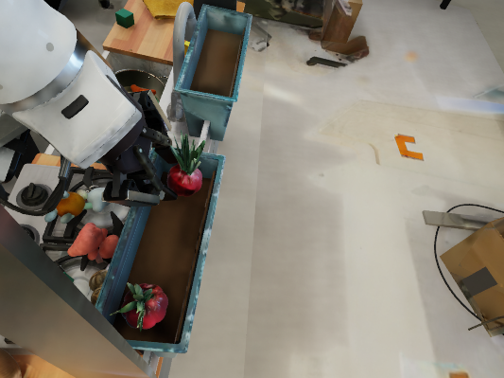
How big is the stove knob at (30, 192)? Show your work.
Physical size: about 3.4 cm
Opposite edges: (25, 187), (41, 203)
Size in the image = sqrt((41 - 25)^2 + (203 - 187)^2) = 23 px
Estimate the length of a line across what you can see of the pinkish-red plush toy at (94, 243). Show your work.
Physical size: about 4.6 cm
Opposite edges: (88, 258), (101, 229)
Size in the image = sqrt((101 - 88)^2 + (258 - 229)^2) = 32 px
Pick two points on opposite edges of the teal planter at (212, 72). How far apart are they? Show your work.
Physical size: about 10.1 cm
Opposite edges: (181, 66), (240, 79)
Size in the image = sqrt((240 - 181)^2 + (79 - 66)^2) = 60 px
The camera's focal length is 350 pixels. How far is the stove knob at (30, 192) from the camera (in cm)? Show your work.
Distance from the camera = focal length * physical size / size in the image = 350 * 3.4 / 23 = 51.7 cm
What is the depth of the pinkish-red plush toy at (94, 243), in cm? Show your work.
Distance from the camera = focal length * physical size / size in the image = 350 * 4.6 / 32 = 50.3 cm
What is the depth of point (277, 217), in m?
1.348
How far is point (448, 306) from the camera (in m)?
1.310
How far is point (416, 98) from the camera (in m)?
2.009
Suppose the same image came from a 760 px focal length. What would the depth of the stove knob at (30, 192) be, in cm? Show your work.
Distance from the camera = focal length * physical size / size in the image = 760 * 3.4 / 23 = 112.3 cm
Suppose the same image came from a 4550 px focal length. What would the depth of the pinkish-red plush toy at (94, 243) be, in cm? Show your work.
Distance from the camera = focal length * physical size / size in the image = 4550 * 4.6 / 32 = 654.1 cm
